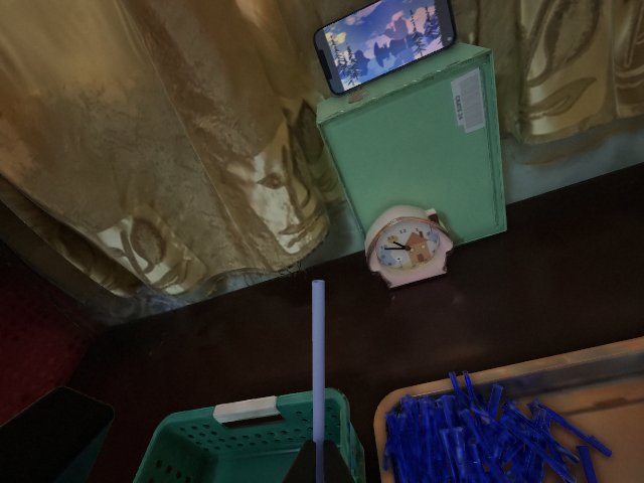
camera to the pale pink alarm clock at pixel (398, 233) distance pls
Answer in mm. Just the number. 417
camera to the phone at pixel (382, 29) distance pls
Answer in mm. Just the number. 383
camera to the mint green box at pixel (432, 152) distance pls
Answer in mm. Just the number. 397
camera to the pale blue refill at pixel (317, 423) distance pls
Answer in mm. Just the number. 86
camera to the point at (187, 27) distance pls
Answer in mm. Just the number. 297
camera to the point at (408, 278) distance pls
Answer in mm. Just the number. 452
